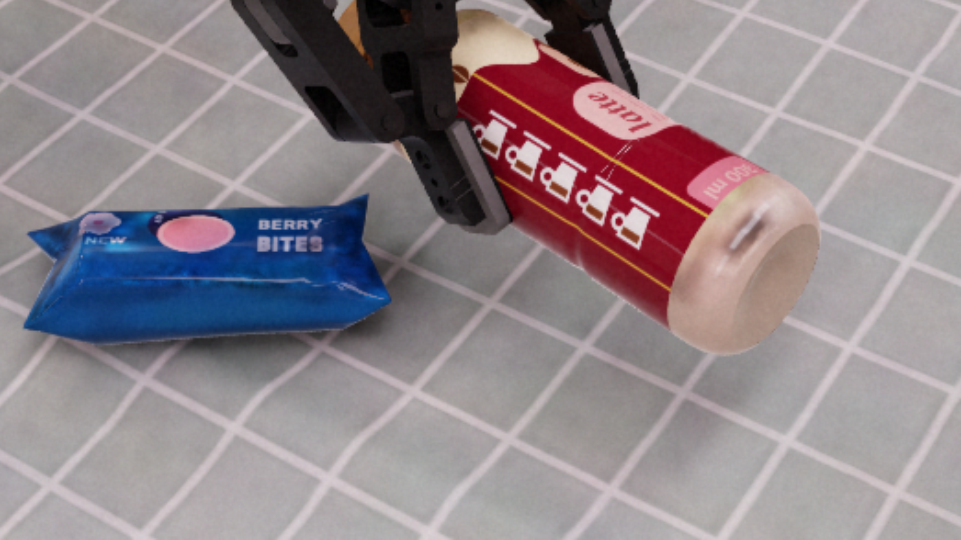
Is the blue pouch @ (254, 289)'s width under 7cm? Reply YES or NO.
YES
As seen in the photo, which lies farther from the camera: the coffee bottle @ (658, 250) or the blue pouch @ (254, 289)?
the blue pouch
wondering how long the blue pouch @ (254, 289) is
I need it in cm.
10.8cm
